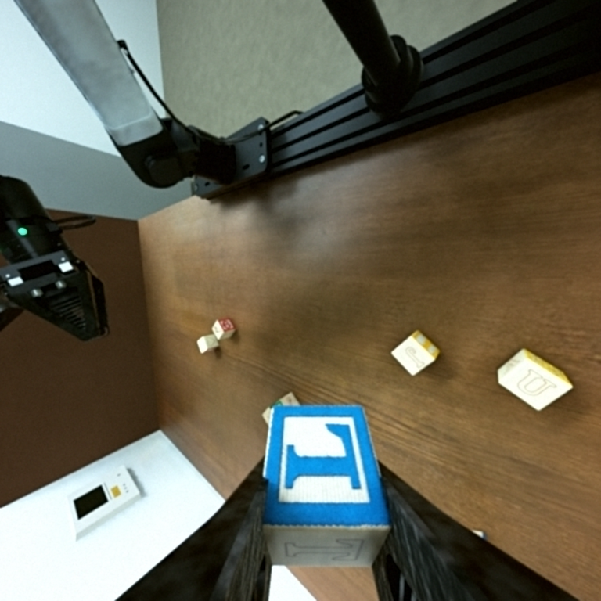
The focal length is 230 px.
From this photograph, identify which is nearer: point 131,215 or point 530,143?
point 530,143

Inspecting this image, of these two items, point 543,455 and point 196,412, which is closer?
point 543,455

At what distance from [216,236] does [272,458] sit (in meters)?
0.495

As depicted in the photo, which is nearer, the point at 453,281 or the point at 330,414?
the point at 330,414

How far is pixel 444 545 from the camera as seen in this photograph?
0.037 meters

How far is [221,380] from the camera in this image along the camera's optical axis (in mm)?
544

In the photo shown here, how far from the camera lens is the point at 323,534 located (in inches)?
2.04

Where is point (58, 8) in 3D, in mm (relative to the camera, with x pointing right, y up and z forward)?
(-189, 228, 180)

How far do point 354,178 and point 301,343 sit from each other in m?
0.247

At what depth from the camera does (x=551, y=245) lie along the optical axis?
0.618ft

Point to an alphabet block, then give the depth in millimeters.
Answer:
(342, 507), 52 millimeters

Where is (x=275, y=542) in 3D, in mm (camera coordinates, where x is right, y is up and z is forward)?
(-6, -57, 54)

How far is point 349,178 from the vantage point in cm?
29.0

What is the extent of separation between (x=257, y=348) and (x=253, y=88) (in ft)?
5.458

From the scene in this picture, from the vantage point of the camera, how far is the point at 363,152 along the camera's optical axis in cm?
27.6

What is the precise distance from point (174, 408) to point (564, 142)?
0.960 m

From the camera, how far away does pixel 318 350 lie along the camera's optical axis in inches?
13.82

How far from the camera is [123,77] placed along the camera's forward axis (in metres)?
0.226
